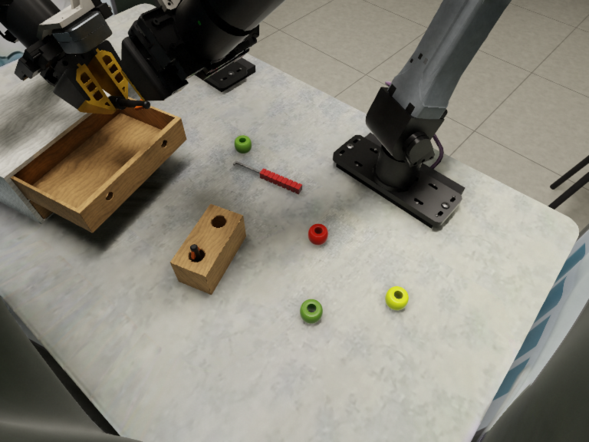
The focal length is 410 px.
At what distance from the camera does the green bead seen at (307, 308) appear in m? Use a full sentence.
The green bead seen at (307, 308) is at a depth of 0.509 m.

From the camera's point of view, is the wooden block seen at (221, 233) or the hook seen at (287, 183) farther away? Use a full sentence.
Measured from the camera, the farther of the hook seen at (287, 183) and the wooden block seen at (221, 233) is the hook.

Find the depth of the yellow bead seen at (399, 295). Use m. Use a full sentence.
From the lens, the yellow bead seen at (399, 295) is about 0.527 m away.

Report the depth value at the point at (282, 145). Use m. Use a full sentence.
The point at (282, 145) appears at a camera distance of 0.699 m.

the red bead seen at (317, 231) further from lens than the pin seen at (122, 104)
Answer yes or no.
yes

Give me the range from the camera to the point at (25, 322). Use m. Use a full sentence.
Relative to the camera, the point at (25, 322) sits at a depth of 0.509 m.

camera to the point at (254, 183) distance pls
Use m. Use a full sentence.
The distance between the lens and the point at (254, 183) is 0.648 m.

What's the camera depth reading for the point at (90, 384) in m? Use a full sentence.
The estimated depth of the point at (90, 384) from the camera is 0.467 m.

